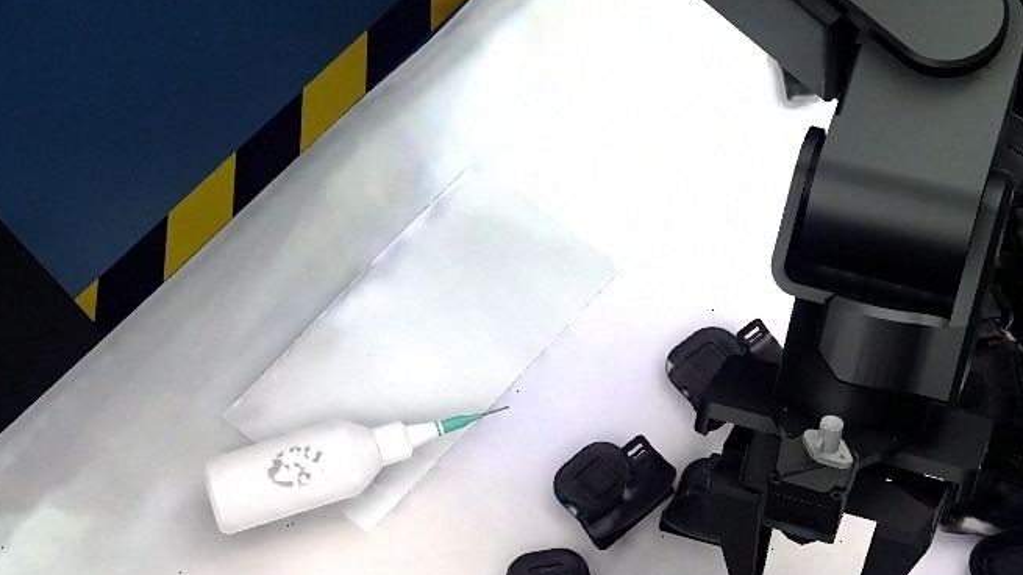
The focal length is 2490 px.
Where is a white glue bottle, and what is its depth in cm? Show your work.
Pixel: (313, 450)
Endpoints: (209, 499), (377, 447)
Apparent size = √((377 - 209)² + (499 - 447)²) = 176 px
True size ≈ 7.8 cm
Distance from the camera = focal length · true size / apparent size = 2490 · 7.8 / 176 = 110.4 cm
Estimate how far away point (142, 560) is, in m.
1.123
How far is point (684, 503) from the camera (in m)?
1.065
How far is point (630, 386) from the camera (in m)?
1.145
